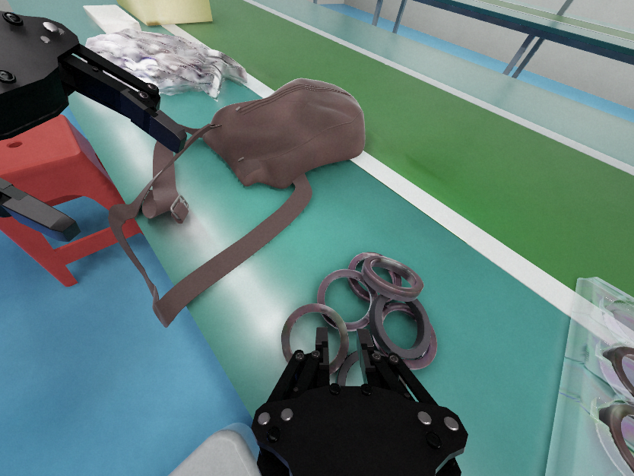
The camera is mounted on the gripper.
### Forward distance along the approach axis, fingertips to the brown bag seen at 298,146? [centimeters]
18.0 cm

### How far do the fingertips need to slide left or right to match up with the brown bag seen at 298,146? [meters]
left 0.050 m

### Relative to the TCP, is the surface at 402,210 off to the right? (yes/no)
yes

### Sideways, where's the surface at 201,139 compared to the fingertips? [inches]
left 8.3 in

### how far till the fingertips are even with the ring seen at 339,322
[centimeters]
2.1 cm

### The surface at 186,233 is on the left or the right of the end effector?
left

